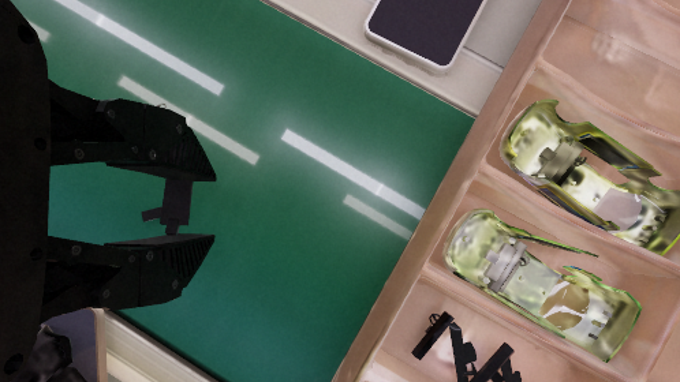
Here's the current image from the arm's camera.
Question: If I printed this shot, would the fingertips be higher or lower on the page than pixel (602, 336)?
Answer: In the shot, the fingertips appear higher than pixel (602, 336).

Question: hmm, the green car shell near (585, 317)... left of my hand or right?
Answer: I'm going with right.

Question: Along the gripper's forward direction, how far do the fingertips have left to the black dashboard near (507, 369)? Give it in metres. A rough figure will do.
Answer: 0.04 m more.

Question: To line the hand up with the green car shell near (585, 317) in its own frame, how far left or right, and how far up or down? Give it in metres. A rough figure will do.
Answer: In the tool frame, pointing the fingers straight at the green car shell near (585, 317) calls for a shift of 0.28 m to the right and 0.08 m down.

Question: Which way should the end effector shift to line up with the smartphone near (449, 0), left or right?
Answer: Right!

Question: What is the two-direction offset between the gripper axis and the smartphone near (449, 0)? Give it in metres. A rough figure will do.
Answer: In the end effector's frame, pointing the fingers straight at the smartphone near (449, 0) calls for a shift of 0.18 m to the right and 0.16 m up.

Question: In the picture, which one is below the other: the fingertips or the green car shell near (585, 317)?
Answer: In the picture, the green car shell near (585, 317) is below the fingertips.

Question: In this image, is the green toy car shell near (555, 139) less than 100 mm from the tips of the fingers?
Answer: No

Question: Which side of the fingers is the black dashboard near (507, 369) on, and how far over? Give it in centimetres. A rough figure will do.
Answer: Roughly 22 cm to the right for the black dashboard near (507, 369).

